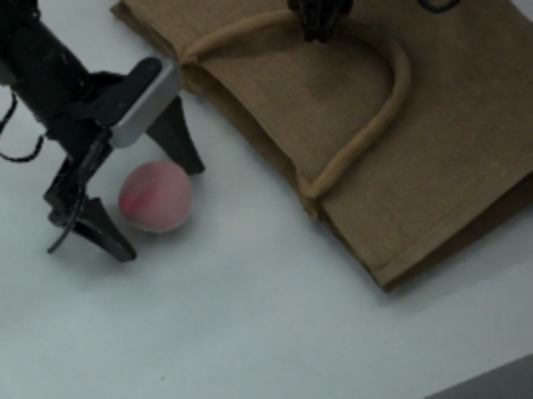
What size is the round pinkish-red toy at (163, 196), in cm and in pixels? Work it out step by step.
Real size ≈ 6.3 cm
Edges: (118, 196), (192, 196)
Apparent size = 192 − 118 = 74 px
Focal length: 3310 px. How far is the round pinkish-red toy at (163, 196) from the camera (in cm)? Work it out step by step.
Depth = focal length × real size ÷ apparent size = 3310 × 6.3 ÷ 74 = 281.8 cm
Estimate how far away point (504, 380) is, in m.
2.735
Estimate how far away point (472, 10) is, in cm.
285.0
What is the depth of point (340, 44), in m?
2.861
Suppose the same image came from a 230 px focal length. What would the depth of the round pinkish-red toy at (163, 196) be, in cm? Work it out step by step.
Depth = focal length × real size ÷ apparent size = 230 × 6.3 ÷ 74 = 19.6 cm
